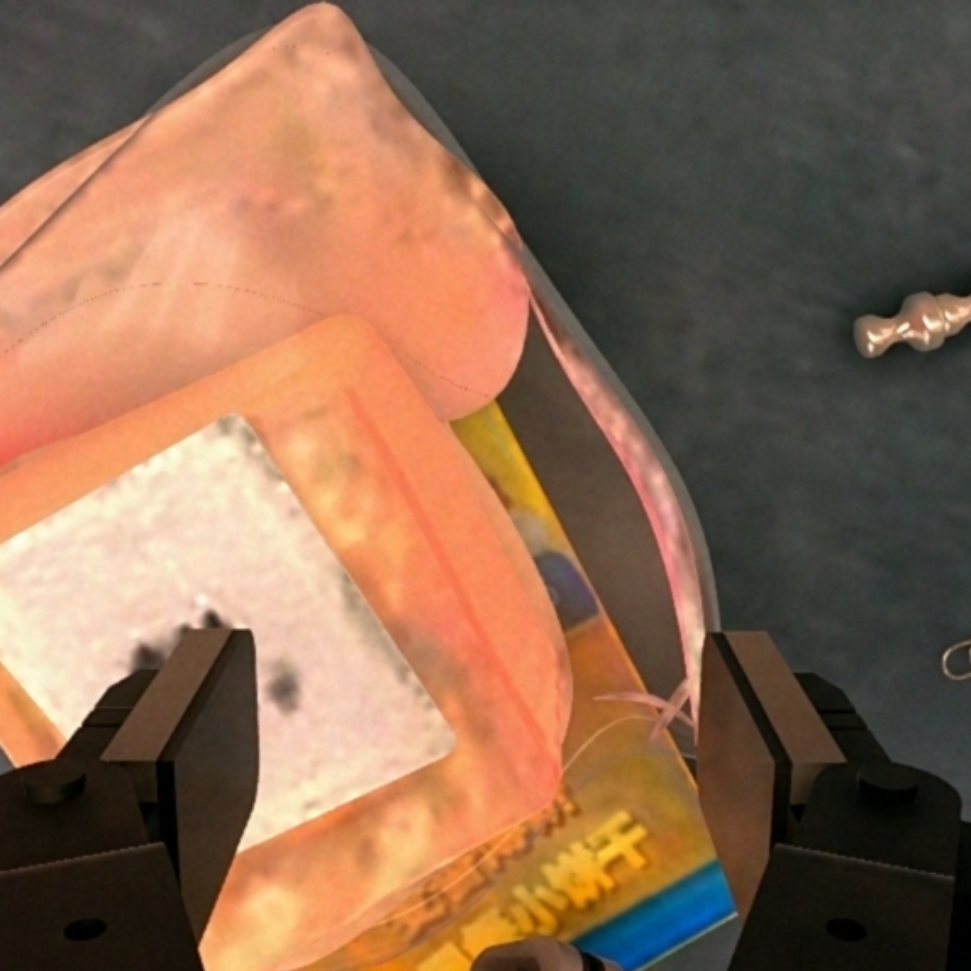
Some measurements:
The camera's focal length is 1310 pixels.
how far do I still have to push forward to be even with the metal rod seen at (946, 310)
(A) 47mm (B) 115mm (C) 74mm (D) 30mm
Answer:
(B)
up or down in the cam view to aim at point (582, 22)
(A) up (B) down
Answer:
(A)
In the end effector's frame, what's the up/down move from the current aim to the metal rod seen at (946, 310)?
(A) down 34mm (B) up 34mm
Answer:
(B)
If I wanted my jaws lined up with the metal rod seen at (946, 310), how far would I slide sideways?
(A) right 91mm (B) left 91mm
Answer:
(A)
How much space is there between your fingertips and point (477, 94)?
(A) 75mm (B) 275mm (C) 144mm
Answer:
(C)
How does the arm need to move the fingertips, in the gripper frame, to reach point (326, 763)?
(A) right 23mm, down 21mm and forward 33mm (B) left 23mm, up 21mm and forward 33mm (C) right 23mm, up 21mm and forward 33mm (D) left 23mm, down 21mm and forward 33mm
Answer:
(D)
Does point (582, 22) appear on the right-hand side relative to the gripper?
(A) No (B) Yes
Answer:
(B)
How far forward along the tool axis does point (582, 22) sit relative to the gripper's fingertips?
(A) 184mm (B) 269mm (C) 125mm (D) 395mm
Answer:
(C)
